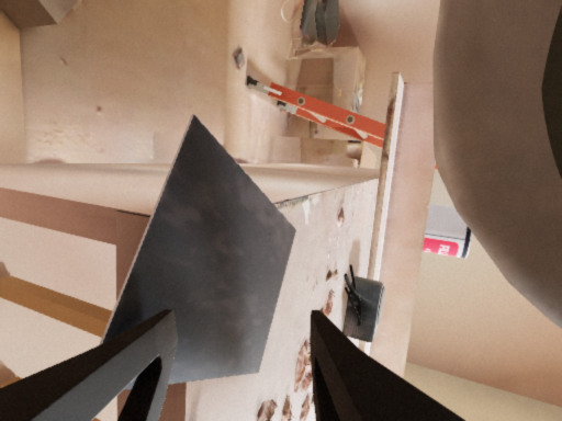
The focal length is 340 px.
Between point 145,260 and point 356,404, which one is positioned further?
point 145,260

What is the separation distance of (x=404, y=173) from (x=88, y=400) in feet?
2.088

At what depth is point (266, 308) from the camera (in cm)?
20.3

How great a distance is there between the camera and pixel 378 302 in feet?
1.456

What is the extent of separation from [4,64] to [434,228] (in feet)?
3.782

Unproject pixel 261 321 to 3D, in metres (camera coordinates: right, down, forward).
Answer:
(-0.011, 0.065, 0.200)

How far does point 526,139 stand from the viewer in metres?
0.015

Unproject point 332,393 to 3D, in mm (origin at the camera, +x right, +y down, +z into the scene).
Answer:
(11, 39, 74)

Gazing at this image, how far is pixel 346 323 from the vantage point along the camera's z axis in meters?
0.454

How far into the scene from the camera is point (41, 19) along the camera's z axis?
687 mm

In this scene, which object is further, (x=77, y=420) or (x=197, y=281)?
(x=197, y=281)

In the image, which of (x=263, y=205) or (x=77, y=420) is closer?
(x=77, y=420)

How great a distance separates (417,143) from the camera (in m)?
0.618

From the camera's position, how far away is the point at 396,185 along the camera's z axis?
0.642 m

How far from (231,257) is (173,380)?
0.054 m

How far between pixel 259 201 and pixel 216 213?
38 millimetres

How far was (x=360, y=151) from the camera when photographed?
1.738 meters
